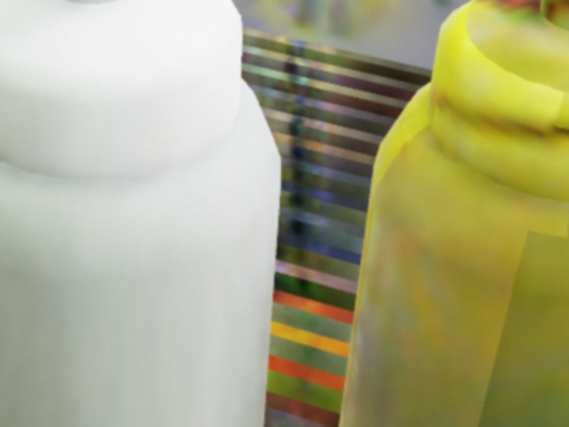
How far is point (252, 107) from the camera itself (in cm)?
19.8

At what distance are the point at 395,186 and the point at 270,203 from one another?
0.024m

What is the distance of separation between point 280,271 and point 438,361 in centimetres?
19.2

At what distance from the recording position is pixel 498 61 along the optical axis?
185 mm

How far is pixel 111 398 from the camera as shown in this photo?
0.195m

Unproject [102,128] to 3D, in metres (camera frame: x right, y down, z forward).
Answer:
(-0.027, -0.013, 0.170)

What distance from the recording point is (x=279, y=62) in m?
0.510

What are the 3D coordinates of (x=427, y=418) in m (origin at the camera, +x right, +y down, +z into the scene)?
(0.027, 0.039, 0.217)

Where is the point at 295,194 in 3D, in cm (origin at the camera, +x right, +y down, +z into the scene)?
(0.4, -0.7, 43.3)

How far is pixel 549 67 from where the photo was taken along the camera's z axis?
18.2 cm

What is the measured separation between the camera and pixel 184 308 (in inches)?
7.38

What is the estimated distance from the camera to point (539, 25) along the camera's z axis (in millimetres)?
188

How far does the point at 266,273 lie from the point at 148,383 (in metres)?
0.029

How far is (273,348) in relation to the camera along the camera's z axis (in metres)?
0.376

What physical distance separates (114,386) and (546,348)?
7.5cm

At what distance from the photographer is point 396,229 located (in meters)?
0.203
